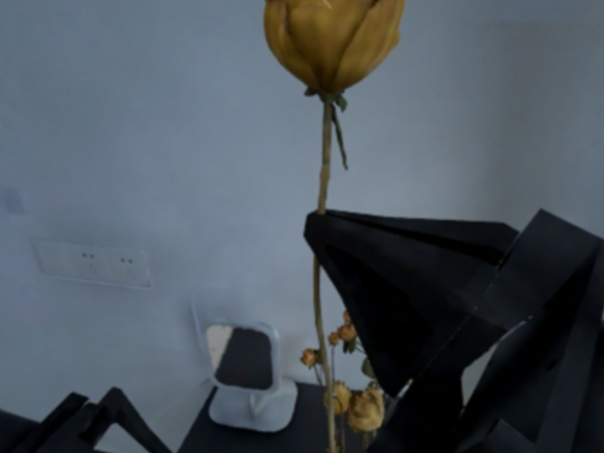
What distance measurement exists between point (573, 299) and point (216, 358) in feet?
2.02

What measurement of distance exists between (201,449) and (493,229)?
0.71 meters

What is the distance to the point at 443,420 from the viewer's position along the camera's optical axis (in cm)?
10.4

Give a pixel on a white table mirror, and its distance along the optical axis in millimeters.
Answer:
[245, 361], 600 millimeters

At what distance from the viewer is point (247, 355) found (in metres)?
0.59

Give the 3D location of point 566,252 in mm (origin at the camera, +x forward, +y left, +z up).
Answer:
(106, -89, -9)

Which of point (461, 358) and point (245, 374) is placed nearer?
point (461, 358)

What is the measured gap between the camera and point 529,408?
7.2cm

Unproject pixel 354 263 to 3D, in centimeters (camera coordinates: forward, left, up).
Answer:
(14.6, -2.4, -1.7)

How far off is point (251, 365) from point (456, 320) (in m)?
0.58

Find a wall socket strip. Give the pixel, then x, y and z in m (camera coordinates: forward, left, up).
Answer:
(119,263), at (0.709, 0.382, -0.081)

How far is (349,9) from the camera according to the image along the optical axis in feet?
0.29

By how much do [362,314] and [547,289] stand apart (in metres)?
0.06

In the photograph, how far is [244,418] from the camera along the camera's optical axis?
2.190 ft

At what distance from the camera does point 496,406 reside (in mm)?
94

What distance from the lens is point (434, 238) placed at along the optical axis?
11.3cm

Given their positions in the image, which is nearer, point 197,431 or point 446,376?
point 446,376

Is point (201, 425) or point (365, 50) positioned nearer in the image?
point (365, 50)

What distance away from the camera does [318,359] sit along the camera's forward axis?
0.35 meters
